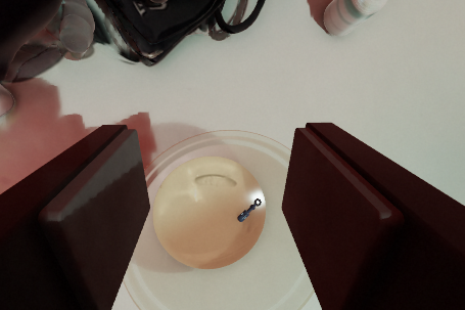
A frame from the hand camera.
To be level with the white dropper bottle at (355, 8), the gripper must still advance 15.9 cm.
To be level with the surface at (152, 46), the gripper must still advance 13.2 cm.
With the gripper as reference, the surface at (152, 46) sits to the left.
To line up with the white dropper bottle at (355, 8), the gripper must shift right.
